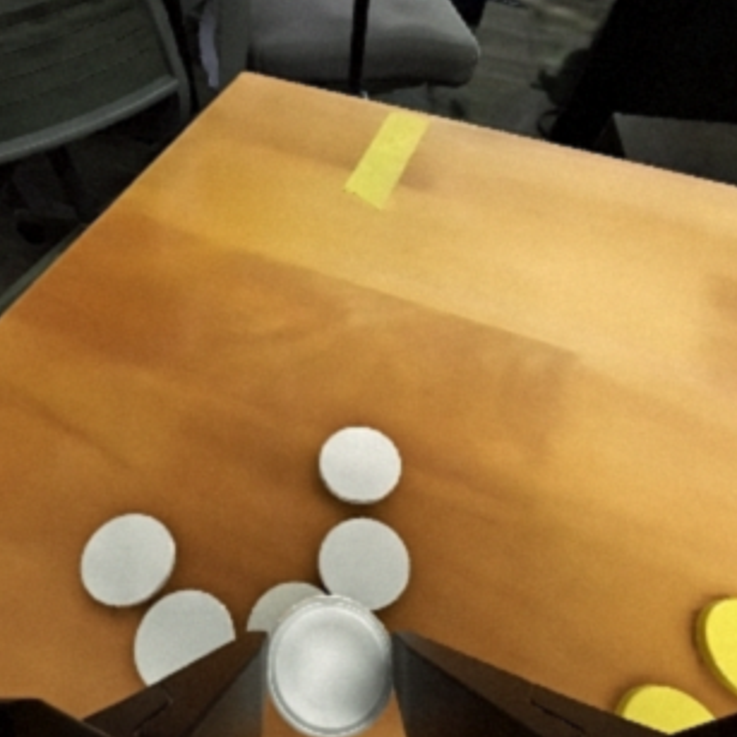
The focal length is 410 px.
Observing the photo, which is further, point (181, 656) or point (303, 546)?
point (303, 546)

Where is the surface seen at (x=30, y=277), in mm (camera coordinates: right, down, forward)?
(-878, -207, 980)

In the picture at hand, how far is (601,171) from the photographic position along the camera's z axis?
0.902ft

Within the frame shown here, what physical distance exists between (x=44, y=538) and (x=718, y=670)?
20.7cm

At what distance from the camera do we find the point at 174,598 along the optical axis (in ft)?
0.329

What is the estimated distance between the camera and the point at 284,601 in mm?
106

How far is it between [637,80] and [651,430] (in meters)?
1.694

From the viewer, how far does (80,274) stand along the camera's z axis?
0.179 m

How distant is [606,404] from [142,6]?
989 mm

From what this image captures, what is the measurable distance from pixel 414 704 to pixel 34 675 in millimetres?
109

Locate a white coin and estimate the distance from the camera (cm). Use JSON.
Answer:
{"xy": [308, 656], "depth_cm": 7.4}

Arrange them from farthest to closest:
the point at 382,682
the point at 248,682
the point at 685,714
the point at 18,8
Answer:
the point at 18,8 → the point at 685,714 → the point at 382,682 → the point at 248,682

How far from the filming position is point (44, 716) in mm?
16

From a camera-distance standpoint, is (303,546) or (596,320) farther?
(596,320)

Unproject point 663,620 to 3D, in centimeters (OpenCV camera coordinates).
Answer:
(8.7, 8.1, 12.7)

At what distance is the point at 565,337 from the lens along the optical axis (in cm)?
19.5

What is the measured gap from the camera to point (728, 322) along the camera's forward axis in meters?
0.214

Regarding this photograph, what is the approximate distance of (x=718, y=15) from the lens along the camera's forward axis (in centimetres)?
144.7
